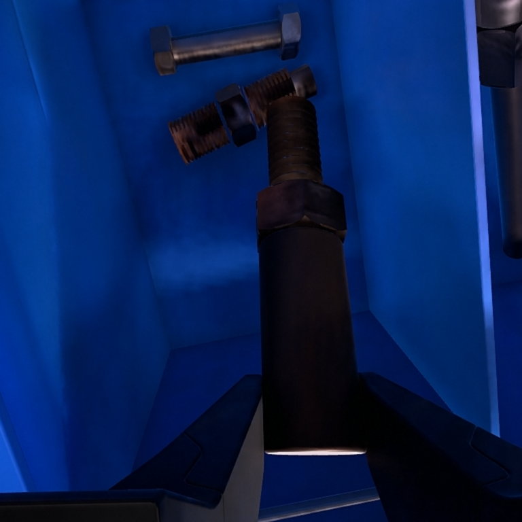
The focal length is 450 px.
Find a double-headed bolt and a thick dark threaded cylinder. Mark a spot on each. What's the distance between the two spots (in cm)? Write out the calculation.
Double-headed bolt: at (266, 34), depth ≈ 17.9 cm
Thick dark threaded cylinder: at (293, 265), depth ≈ 10.4 cm
Difference across the image ≈ 9.2 cm
Depth difference = 17.9 - 10.4 = 7.5 cm
Distance = √(difference across the image² + depth difference²) = √(9.2² + 7.5²) = 11.9 cm
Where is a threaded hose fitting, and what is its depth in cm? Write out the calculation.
Pixel: (236, 112)
Edges: (224, 119), (315, 83)
Size in the image = √((315 - 224)² + (119 - 83)²) = 98 px
Physical size ≈ 4.0 cm
Distance from the camera = focal length × physical size / size in the image = 450 × 4.0 / 98 = 18.4 cm
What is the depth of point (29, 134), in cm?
11.5
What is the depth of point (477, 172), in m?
0.10
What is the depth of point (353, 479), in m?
0.12
